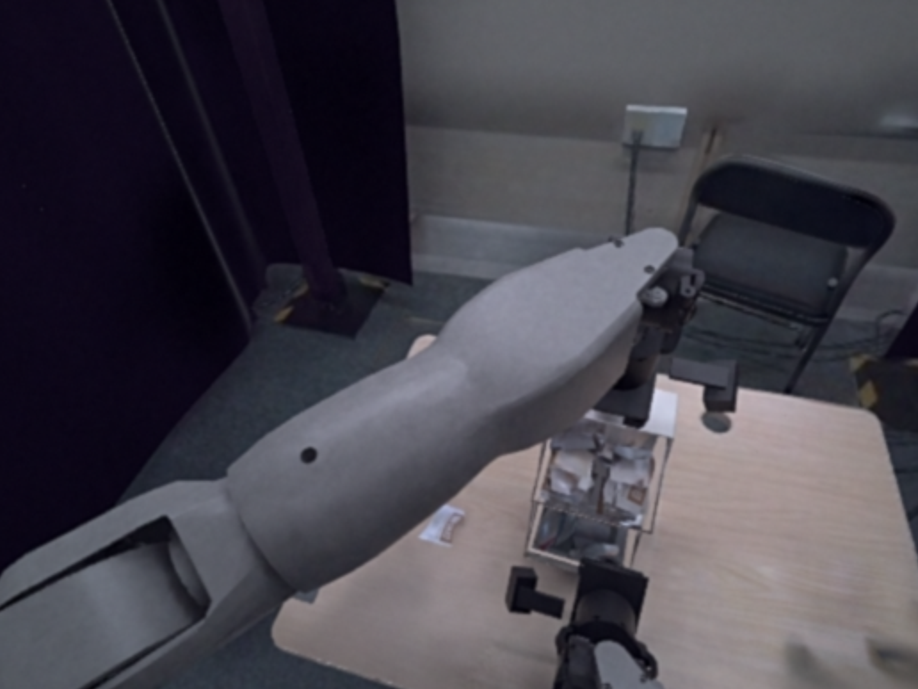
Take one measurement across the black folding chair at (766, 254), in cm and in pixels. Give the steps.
Actual size ≈ 46.2 cm
Edges: (688, 205), (842, 302)
Size in the image = √((842 - 688)² + (302 - 205)²) = 182 px
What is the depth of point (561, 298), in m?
0.36
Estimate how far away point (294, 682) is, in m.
1.31
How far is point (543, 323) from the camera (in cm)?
34.8
